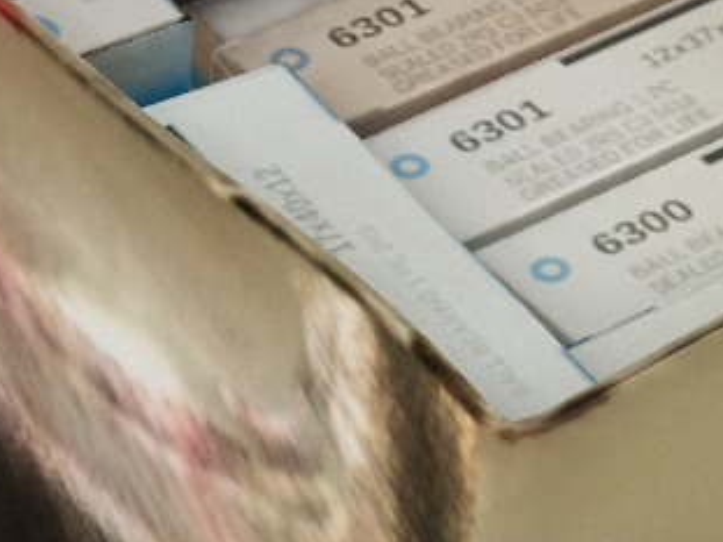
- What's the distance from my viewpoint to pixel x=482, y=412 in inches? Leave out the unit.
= 19.5
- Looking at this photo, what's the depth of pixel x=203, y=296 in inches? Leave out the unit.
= 20.9
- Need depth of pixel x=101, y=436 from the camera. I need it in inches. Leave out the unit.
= 21.8
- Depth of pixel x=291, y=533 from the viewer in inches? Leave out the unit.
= 21.0
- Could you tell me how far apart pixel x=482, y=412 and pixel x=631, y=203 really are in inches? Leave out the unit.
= 2.6
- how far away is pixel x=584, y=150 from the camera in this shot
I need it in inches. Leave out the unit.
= 22.1
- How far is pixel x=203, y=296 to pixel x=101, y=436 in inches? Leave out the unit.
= 1.1
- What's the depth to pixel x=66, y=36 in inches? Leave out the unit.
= 22.1
